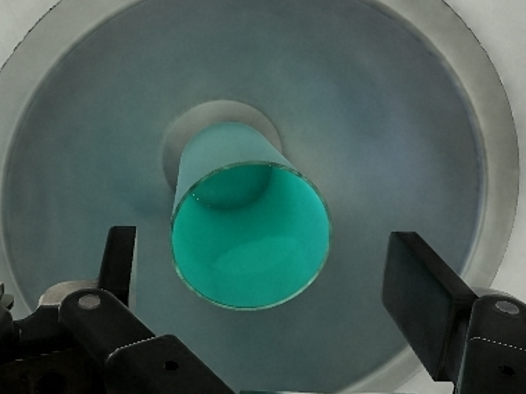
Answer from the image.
How far is the teal cup near [257, 257] from me, looking through this camera? (Unit: metres) Roughly is fine.
=> Approx. 0.21m
Before I do anything, I need to know how wide the teal cup near [257, 257] is. (Unit: metres) Roughly is fine.
=> Approx. 0.06m
